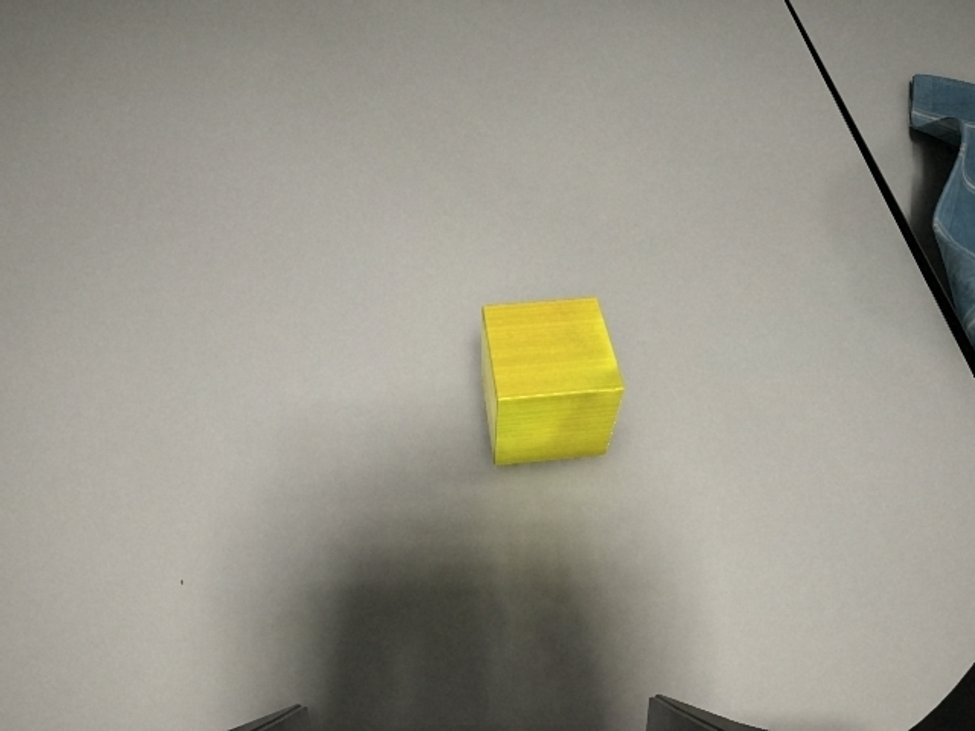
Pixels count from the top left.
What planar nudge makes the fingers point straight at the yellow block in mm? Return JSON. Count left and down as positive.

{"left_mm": -25, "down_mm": -10}

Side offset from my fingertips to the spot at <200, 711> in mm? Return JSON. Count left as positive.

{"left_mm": 97}

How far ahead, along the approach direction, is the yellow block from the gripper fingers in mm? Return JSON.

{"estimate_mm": 130}

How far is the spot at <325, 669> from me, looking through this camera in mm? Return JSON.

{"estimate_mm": 244}

